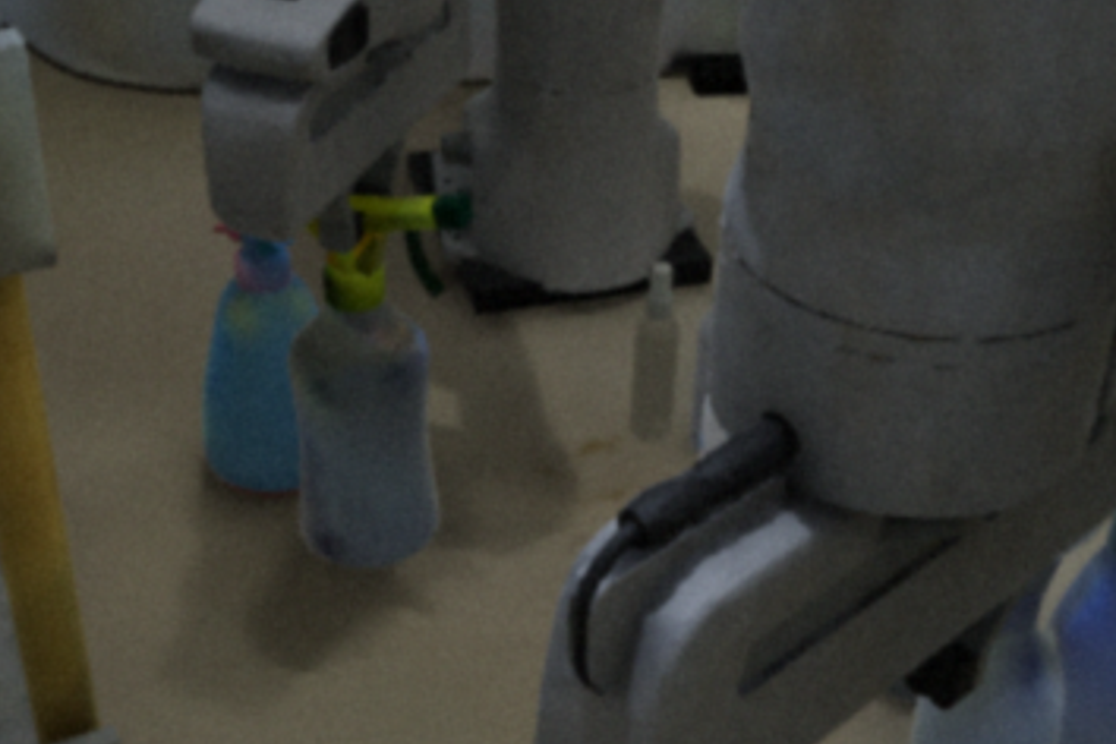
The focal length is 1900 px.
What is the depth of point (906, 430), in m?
0.39
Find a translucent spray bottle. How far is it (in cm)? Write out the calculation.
Position in the image: (376, 427)
Endpoints: (300, 438), (428, 430)
Span in the image = sqrt((428 - 300)^2 + (438 - 430)^2) = 128 px
Actual span: about 6.7 cm
Distance from the camera = focal length * actual span / span in the image = 1900 * 6.7 / 128 = 99.5 cm
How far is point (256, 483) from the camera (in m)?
1.11
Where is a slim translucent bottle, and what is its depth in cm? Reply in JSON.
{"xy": [660, 389], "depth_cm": 116.0}
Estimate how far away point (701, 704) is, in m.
0.40
